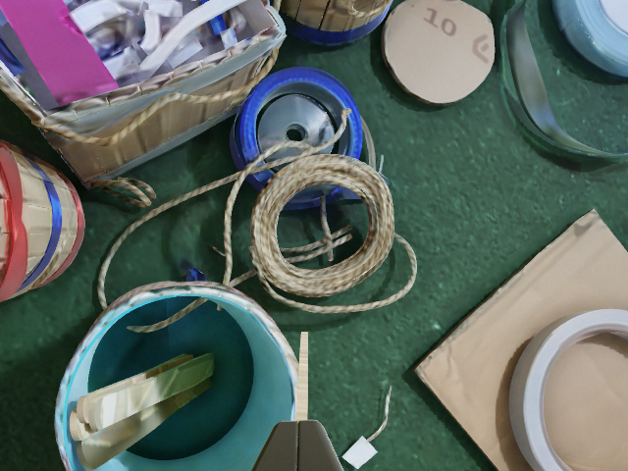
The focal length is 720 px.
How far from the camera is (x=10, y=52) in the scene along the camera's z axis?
0.803ft

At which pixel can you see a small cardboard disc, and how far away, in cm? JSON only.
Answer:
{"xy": [418, 43], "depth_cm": 37.2}

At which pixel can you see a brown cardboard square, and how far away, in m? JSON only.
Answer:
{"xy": [508, 324], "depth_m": 0.370}

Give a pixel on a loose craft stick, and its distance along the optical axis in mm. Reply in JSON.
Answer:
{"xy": [304, 389], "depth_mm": 143}

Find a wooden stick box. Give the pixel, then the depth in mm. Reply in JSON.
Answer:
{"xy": [186, 99], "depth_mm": 248}

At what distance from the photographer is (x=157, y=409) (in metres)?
0.273

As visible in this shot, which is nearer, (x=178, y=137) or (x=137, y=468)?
(x=137, y=468)

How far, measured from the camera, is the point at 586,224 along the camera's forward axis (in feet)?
1.257

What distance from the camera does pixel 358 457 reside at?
352 mm

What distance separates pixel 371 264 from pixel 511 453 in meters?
0.121

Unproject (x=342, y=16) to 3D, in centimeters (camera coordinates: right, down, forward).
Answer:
(1.3, -10.2, 33.4)

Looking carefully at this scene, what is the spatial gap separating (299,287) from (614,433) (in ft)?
0.605

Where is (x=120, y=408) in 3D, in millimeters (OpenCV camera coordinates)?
(-63, 56, 234)

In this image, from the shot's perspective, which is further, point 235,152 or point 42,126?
point 235,152

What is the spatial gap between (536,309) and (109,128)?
0.233 meters

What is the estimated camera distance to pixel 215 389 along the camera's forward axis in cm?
33.7

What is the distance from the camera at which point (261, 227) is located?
12.61 inches

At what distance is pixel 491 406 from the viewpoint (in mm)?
363

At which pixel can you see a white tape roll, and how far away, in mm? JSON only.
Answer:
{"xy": [525, 375], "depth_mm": 353}

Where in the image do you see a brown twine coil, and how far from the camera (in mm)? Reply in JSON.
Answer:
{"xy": [267, 248], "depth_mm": 325}

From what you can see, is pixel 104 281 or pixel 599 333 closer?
pixel 104 281

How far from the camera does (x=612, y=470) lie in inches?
14.60

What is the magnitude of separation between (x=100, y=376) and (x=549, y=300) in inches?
8.96
